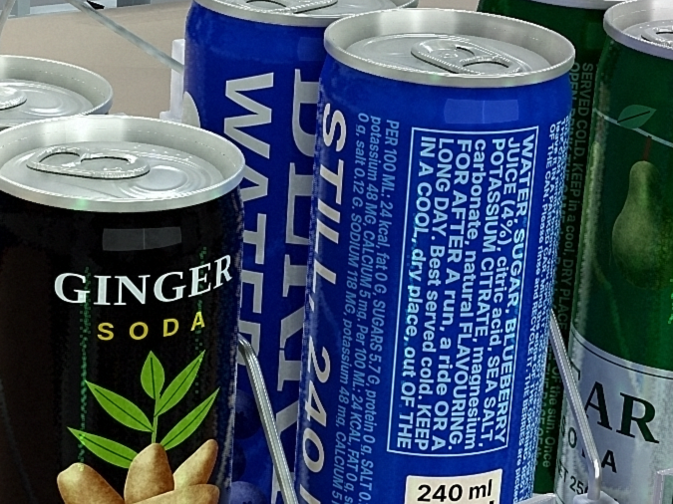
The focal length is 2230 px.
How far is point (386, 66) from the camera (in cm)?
43.6
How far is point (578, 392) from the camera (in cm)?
48.8
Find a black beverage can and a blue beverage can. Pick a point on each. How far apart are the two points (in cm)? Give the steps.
Black beverage can: pixel (145, 351), depth ~ 41.6 cm
Blue beverage can: pixel (389, 410), depth ~ 45.7 cm
Difference in the image plane ~ 5.1 cm
Depth difference = 45.7 - 41.6 = 4.1 cm
Distance = sqrt(difference in the image plane**2 + depth difference**2) = sqrt(5.1**2 + 4.1**2) = 6.5 cm
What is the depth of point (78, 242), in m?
0.41
